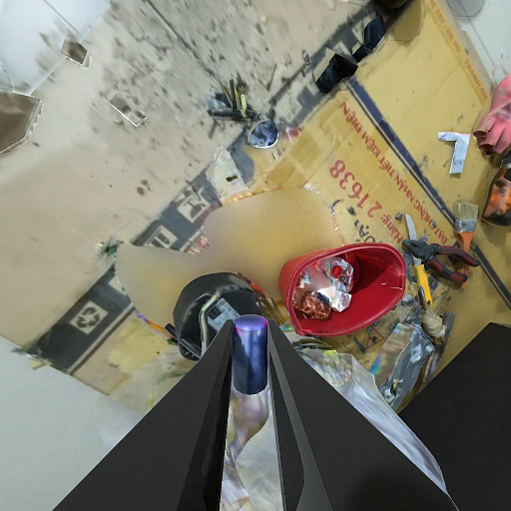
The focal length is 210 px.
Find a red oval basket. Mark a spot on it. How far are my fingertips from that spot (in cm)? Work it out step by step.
Where the fingertips would meet: at (250, 328), depth ≈ 10.5 cm
Red oval basket: at (380, 264), depth ≈ 35.0 cm
Ahead = object depth - fingertip depth = 35.0 - 10.5 = 24.5 cm
Right of the fingertips ≈ 21.4 cm
Down from the fingertips ≈ -2.1 cm
Distance = √(ahead² + right² + down²) = √(24.5² + 21.4² + (-2.1)²) = 32.6 cm
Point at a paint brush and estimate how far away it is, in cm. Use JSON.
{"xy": [462, 228], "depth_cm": 43.9}
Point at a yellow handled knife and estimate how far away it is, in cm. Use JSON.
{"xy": [419, 271], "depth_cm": 42.4}
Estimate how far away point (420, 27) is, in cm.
39.3
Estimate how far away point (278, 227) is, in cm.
34.8
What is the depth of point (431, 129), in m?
0.411
